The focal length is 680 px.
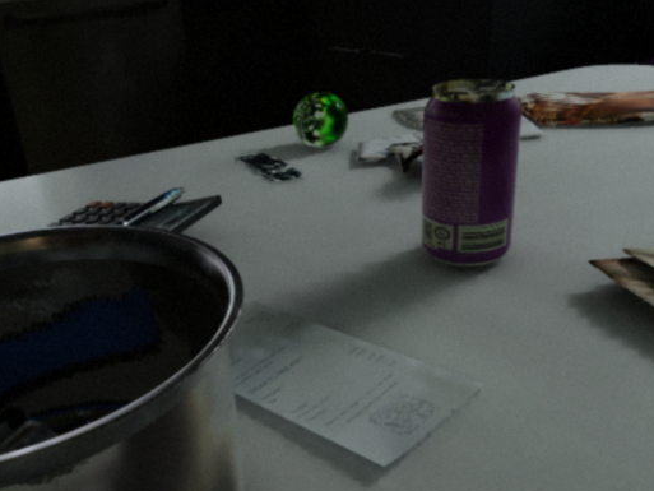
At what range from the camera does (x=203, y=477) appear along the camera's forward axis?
229 mm

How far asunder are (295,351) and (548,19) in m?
1.51

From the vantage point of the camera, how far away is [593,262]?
1.505 feet

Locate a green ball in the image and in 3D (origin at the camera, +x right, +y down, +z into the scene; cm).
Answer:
(312, 128), at (-1.7, -13.2, 78.8)

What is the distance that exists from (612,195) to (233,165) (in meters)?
0.39

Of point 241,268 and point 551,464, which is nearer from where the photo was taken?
point 551,464

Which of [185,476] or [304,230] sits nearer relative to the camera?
[185,476]

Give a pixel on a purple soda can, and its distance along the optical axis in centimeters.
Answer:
(451, 212), 48.3 centimeters

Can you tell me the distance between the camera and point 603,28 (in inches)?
69.96

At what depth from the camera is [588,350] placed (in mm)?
394

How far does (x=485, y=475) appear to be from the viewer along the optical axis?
0.997 ft

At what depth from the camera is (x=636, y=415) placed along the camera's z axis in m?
0.34

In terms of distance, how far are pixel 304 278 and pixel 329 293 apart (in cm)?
3.2

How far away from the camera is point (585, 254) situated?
1.681ft

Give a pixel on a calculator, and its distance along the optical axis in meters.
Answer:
[180, 219], 0.537 meters

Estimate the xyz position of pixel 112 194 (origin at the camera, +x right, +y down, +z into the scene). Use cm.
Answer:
(-21.9, -5.2, 69.7)

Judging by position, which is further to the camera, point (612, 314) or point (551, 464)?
point (612, 314)

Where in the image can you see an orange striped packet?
(620, 107)

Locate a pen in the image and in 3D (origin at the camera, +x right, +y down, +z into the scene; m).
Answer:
(135, 218), at (-0.155, -0.021, 0.551)

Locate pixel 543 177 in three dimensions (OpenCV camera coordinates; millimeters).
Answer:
(209, -64, 676)

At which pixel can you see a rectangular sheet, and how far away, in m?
[393, 398], 0.356 m

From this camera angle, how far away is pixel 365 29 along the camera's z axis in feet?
6.87

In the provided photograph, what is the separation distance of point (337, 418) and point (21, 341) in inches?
6.29
